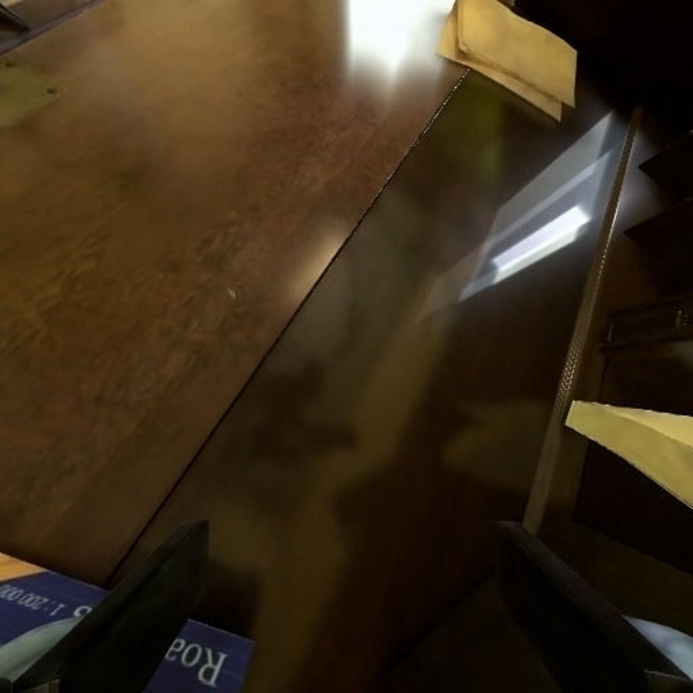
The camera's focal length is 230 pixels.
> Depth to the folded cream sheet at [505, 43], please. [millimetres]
264 millimetres
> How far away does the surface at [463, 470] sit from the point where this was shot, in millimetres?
166 millimetres
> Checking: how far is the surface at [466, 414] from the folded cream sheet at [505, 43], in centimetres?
41.8 centimetres
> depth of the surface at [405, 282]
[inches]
7.3 inches
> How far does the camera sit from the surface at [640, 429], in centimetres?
14.4 centimetres
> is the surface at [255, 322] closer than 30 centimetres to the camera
yes
